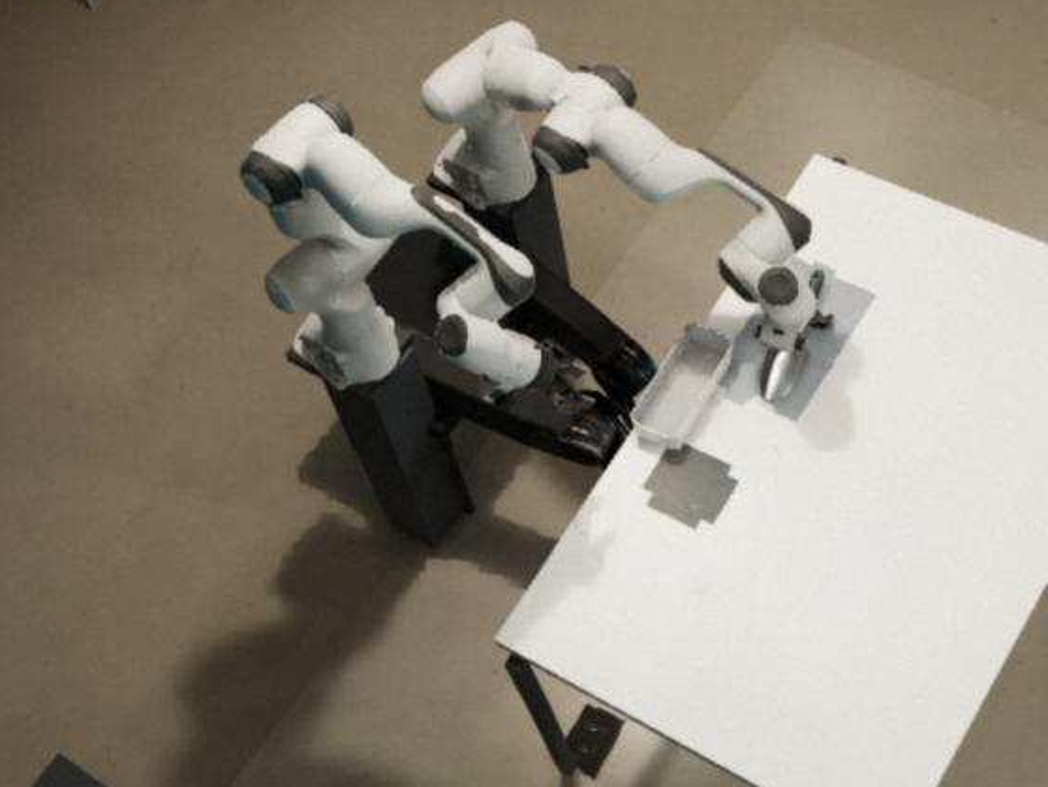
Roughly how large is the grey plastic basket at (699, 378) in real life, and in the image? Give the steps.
Real size ≈ 25.3 cm
Opposite edges: (648, 439), (716, 330)
Size in the image = √((716 - 648)² + (439 - 330)²) = 128 px
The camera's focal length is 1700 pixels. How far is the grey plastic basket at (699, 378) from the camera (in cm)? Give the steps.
Depth = focal length × real size / size in the image = 1700 × 25.3 / 128 = 336.0 cm
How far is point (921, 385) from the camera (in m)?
3.18
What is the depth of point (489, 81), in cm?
315.6
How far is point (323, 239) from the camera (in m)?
3.11
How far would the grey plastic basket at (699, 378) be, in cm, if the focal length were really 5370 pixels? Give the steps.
Depth = focal length × real size / size in the image = 5370 × 25.3 / 128 = 1061.4 cm
